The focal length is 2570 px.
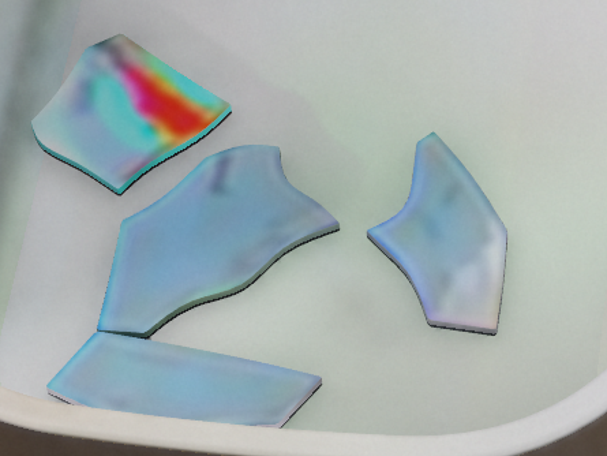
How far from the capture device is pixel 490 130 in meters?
0.571

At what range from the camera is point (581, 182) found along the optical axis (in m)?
0.563

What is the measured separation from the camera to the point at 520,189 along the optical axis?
0.563 metres

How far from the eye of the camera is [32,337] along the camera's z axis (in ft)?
1.809

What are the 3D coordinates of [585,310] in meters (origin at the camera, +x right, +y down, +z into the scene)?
(0.060, 0.018, 0.546)

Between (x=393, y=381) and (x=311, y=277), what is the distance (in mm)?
31

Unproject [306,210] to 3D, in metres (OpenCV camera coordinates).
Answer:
(0.001, -0.004, 0.560)

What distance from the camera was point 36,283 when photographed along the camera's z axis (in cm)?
55.8

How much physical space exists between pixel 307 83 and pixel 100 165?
0.167ft

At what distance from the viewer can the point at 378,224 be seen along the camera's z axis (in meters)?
0.561

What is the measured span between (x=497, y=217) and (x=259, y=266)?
0.053 metres

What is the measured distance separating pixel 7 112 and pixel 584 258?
133 millimetres

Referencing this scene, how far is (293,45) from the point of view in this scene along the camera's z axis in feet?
1.926

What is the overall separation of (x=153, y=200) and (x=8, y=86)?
43mm

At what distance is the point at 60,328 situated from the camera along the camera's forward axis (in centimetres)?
55.2

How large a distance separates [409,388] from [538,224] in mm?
49

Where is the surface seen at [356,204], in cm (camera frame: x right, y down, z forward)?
(1.2, -0.5, 56.4)

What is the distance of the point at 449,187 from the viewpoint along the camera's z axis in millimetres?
561
